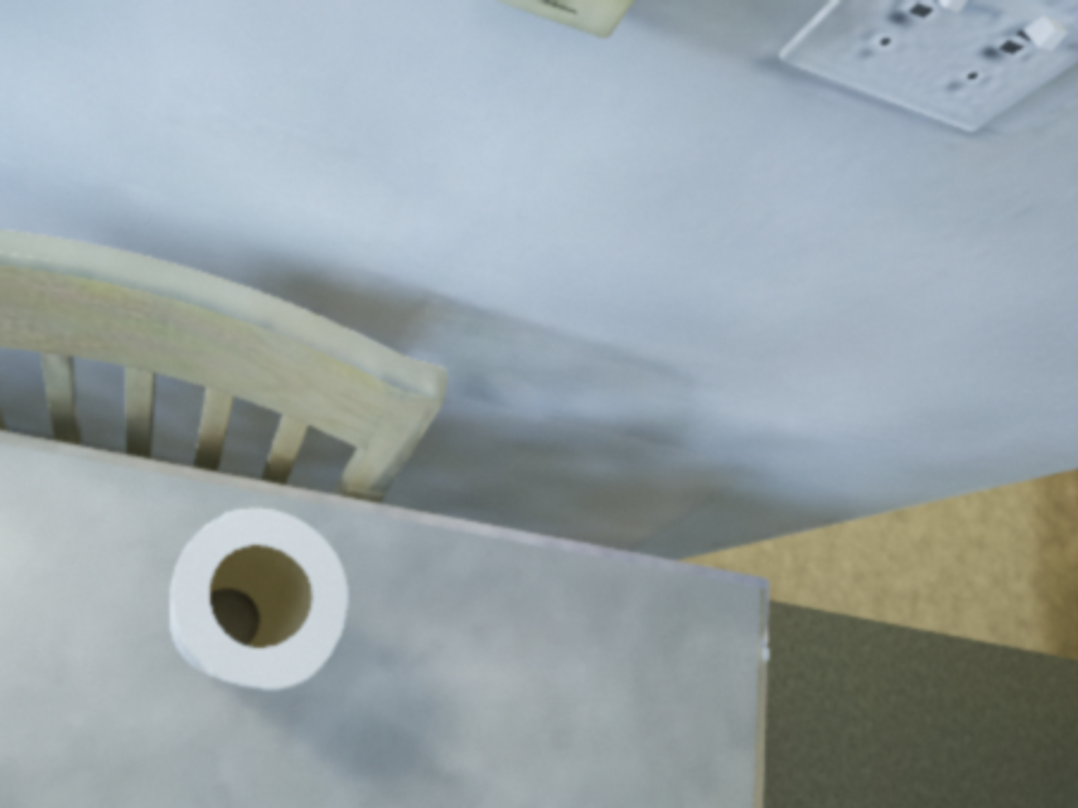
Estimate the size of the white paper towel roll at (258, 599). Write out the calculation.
Real span ≈ 8.1 cm
Opposite edges: (237, 683), (280, 512)
Span in the image = √((280 - 237)² + (683 - 512)²) = 176 px
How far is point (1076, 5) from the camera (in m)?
0.333
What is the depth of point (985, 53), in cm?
36.1
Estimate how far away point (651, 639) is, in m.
0.761
